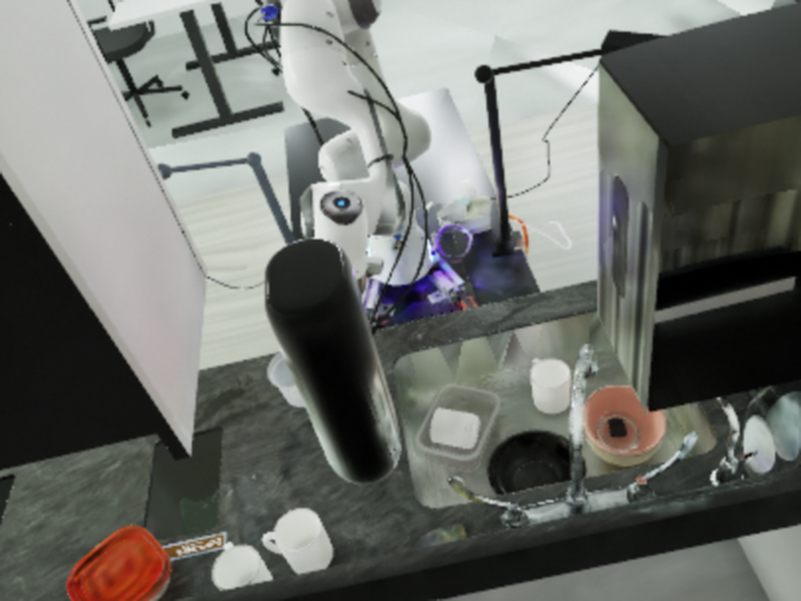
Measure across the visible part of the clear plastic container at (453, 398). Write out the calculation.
Actual size ≈ 17.7 cm
Edge pixels: (442, 464), (472, 387)
Apparent size = √((472 - 442)² + (464 - 387)²) = 83 px
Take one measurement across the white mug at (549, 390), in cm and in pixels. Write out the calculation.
Actual size ≈ 11.3 cm
Edge pixels: (549, 358), (549, 413)
Apparent size = 413 - 358 = 55 px
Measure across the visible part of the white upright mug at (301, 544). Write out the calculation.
Actual size ≈ 8.0 cm
Edge pixels: (286, 560), (322, 525)
Apparent size = √((322 - 286)² + (560 - 525)²) = 50 px
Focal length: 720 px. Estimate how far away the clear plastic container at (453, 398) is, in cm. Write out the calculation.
Distance = focal length · actual size / apparent size = 720 · 17.7 / 83 = 153.5 cm
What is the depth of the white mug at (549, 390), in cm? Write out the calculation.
Distance = focal length · actual size / apparent size = 720 · 11.3 / 55 = 147.9 cm
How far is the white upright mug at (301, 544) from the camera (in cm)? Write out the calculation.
Distance = focal length · actual size / apparent size = 720 · 8.0 / 50 = 115.2 cm
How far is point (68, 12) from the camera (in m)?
0.769
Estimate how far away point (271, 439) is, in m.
1.416
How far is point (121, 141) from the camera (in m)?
0.838
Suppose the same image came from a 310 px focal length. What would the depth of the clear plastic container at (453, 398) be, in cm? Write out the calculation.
Distance = focal length · actual size / apparent size = 310 · 17.7 / 83 = 66.1 cm
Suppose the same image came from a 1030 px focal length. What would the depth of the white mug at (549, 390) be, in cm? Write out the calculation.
Distance = focal length · actual size / apparent size = 1030 · 11.3 / 55 = 211.6 cm
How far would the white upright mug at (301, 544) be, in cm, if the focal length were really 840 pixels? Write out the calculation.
Distance = focal length · actual size / apparent size = 840 · 8.0 / 50 = 134.4 cm
